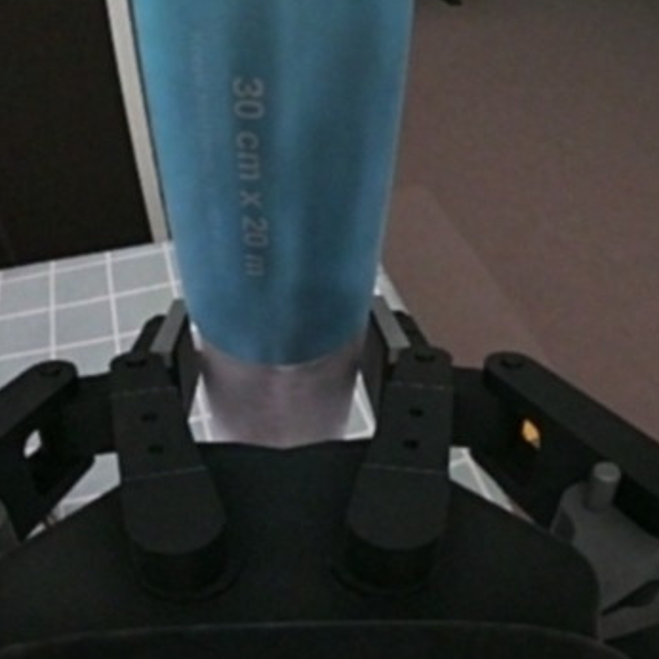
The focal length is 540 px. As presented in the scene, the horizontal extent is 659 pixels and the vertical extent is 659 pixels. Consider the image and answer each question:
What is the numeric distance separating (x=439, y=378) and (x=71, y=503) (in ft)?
0.853

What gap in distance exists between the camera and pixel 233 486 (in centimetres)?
8.0

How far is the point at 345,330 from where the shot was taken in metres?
0.118

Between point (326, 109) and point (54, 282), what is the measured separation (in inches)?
14.85

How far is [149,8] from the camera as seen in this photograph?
0.203 feet

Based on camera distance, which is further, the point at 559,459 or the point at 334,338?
the point at 334,338

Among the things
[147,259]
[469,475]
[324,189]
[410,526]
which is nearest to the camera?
[410,526]

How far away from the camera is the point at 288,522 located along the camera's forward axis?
0.241 feet

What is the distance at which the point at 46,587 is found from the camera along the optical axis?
5.7cm

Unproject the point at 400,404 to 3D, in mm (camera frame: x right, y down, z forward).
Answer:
(12, 13, 91)

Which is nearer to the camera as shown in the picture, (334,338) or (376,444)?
(376,444)

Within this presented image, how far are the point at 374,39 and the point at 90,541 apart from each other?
79 mm

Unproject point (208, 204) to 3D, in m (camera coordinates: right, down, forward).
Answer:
(-0.020, -0.020, 0.085)

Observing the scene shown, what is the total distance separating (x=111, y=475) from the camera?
29.7cm

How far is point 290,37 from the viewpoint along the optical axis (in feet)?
0.199

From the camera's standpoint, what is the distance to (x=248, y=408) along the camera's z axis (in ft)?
0.447

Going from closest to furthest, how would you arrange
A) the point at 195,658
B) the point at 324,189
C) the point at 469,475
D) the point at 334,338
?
the point at 195,658 < the point at 324,189 < the point at 334,338 < the point at 469,475

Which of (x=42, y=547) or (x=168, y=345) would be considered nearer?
(x=42, y=547)

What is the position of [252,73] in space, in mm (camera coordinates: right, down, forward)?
(-10, -33, 64)

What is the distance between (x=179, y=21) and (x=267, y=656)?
69mm

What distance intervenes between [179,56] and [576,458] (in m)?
0.092

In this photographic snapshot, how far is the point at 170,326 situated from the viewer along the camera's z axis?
0.132 meters
